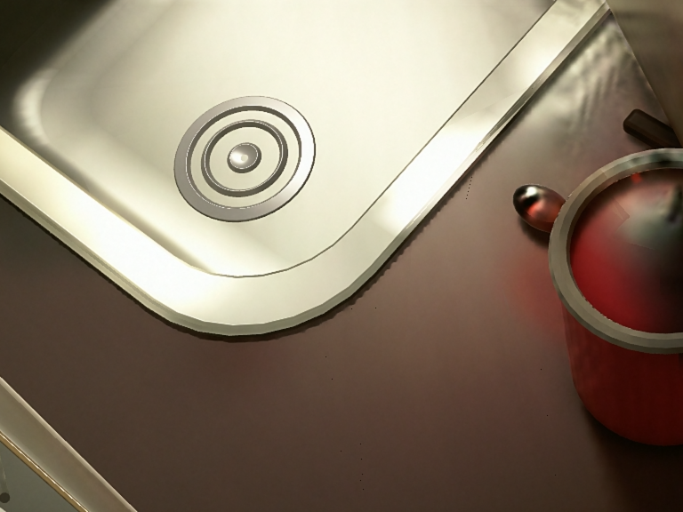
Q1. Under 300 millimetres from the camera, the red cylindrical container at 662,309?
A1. no

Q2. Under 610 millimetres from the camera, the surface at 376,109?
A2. no

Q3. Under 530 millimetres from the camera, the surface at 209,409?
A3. no

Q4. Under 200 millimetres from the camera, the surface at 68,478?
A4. no

